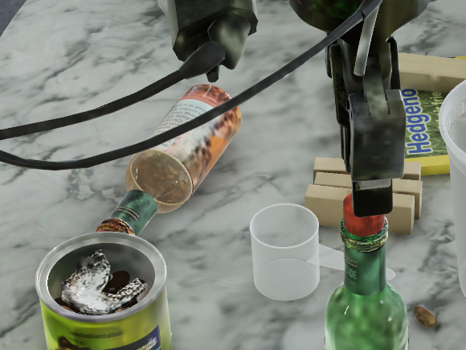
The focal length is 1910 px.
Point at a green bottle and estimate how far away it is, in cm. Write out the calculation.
Location: (354, 349)
Edge pixels: (324, 321), (408, 321)
Span in pixels = 408 - 324 = 84 px
Real span: about 5.0 cm
Depth = focal length * real span / span in pixels = 1910 * 5.0 / 84 = 113.7 cm
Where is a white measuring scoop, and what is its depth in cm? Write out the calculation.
Location: (279, 230)
Edge pixels: (260, 210), (313, 290)
Span in pixels = sqrt((313 - 260)^2 + (290 - 210)^2) = 96 px
Real span: about 6.5 cm
Depth = focal length * real span / span in pixels = 1910 * 6.5 / 96 = 129.3 cm
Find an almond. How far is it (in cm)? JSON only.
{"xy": [421, 313], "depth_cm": 125.9}
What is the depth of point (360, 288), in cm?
111.1
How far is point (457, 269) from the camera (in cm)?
130.1
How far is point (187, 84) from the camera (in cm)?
149.0
